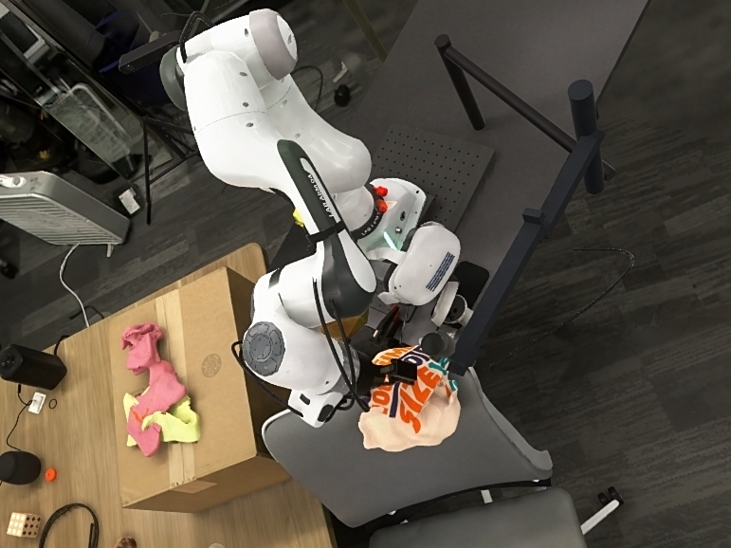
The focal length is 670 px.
Q1. What depth does the camera see the spot at pixel (502, 484) at? (in feet) Just the number.
A1. 5

Q2. Is the black speaker seen at (39, 372) nearer to the point the photo was taken from than the spot at pixel (210, 433)? Answer yes or no.
A2. No.

Q3. At what distance from the camera does the headset seen at (441, 254) appear? (in feet) Just the number.
A3. 4

Q4. farther from camera: the spot at pixel (13, 384) or the spot at pixel (521, 476)?
A4. spot at pixel (13, 384)

